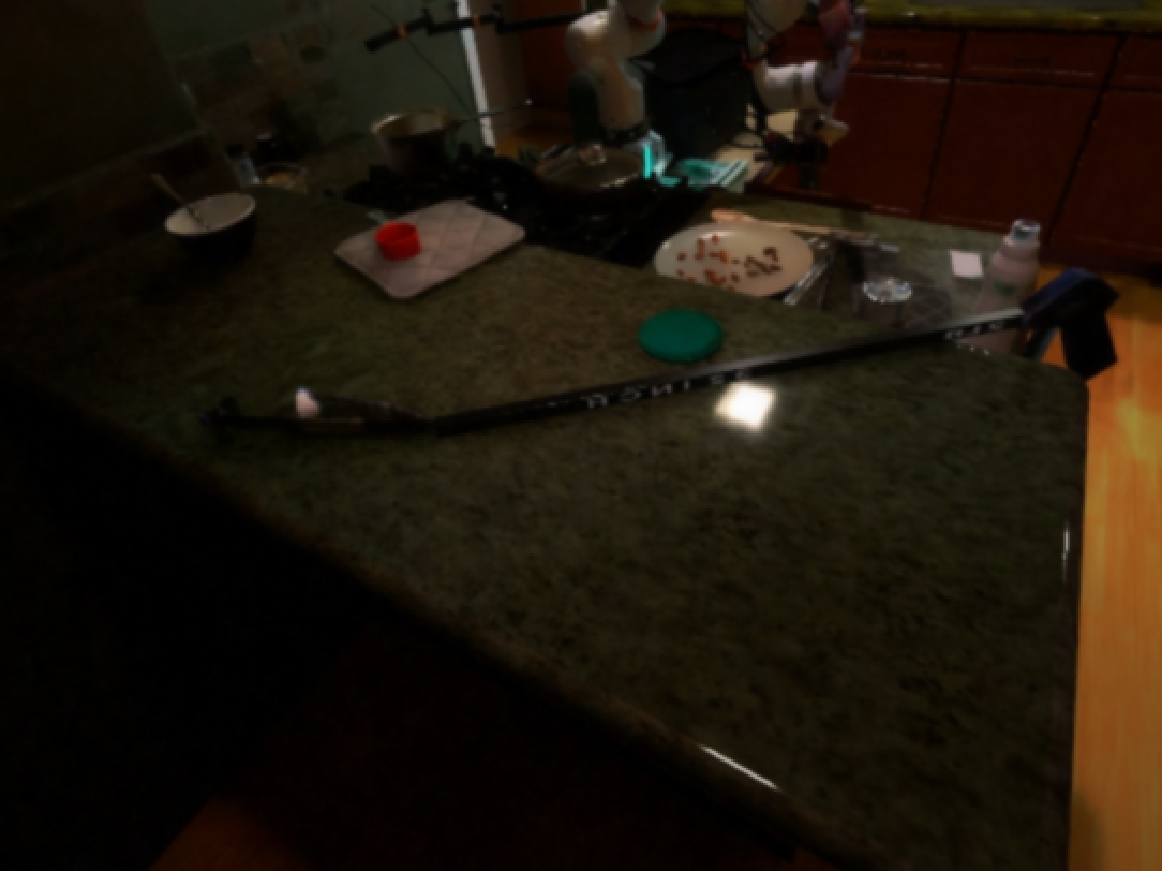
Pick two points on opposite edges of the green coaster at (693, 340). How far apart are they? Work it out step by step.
Real span ≈ 9.0 cm
Opposite edges: (639, 336), (724, 336)
Span in the image = 724 − 639 = 85 px
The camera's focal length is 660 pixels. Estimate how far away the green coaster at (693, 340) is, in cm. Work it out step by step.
Depth = focal length × real span / span in the image = 660 × 9.0 / 85 = 69.9 cm
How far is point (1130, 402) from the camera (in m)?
2.03
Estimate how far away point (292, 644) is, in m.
1.48
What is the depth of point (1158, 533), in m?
1.68
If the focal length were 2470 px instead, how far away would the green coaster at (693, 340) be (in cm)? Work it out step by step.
Depth = focal length × real span / span in the image = 2470 × 9.0 / 85 = 261.5 cm
